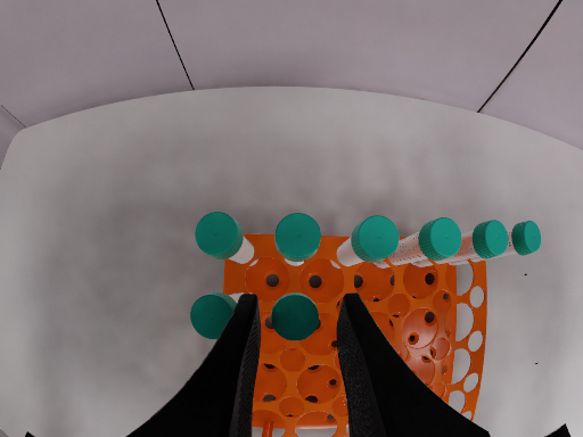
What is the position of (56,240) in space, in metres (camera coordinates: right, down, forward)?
(-0.292, 0.028, 0.228)

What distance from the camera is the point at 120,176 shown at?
247 mm

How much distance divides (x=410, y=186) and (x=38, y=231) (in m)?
0.465

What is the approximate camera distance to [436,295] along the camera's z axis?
0.208 meters

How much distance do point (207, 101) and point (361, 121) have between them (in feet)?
0.580

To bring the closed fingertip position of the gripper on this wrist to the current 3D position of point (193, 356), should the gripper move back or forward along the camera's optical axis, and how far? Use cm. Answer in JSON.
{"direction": "forward", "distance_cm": 10.7}

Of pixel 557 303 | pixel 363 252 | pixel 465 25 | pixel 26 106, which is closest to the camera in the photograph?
pixel 363 252

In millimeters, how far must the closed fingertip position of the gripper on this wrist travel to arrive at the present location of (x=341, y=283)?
124

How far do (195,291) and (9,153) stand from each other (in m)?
0.484

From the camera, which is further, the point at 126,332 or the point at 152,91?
the point at 152,91

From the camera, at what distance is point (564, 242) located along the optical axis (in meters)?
0.227

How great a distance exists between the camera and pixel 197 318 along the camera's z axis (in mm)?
101

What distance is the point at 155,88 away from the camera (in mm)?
292

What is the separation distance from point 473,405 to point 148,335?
11.76 inches

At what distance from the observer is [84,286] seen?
0.215m

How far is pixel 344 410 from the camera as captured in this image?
182 millimetres

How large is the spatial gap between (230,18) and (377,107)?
0.617 feet

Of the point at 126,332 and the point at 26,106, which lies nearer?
the point at 126,332

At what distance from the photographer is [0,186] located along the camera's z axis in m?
0.250

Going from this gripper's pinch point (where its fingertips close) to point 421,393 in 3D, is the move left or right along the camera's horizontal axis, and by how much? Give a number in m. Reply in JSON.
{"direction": "right", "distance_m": 0.028}

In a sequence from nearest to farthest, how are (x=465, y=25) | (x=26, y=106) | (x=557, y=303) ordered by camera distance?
(x=465, y=25), (x=557, y=303), (x=26, y=106)

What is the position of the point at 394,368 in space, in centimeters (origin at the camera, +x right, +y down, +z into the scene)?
(2.7, 3.9, 5.6)

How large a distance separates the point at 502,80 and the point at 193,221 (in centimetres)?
40.4

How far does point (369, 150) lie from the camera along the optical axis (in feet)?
0.833

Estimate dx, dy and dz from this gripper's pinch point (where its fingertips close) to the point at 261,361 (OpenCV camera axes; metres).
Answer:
(-0.023, 0.059, 0.057)

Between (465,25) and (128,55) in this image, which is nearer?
(465,25)

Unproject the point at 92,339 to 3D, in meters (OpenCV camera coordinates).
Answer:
(-0.215, 0.131, 0.201)
